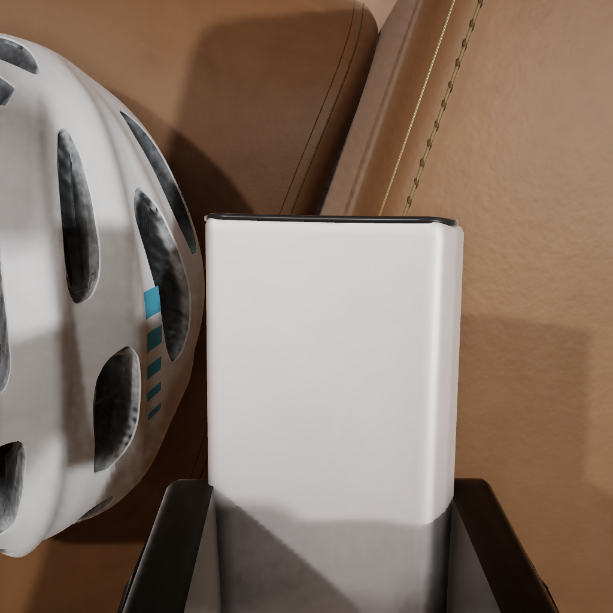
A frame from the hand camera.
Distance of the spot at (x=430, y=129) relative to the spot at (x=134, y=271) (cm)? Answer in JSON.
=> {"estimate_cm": 16.8}
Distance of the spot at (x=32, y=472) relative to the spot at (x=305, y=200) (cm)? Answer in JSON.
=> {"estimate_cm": 18.9}
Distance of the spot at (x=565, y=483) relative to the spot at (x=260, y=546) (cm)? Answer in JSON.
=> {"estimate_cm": 8.4}
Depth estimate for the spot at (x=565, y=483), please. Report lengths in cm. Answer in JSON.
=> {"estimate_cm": 14.6}
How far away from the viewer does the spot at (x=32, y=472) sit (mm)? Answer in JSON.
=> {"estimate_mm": 267}
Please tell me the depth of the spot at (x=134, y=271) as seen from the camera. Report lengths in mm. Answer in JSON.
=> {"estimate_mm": 270}
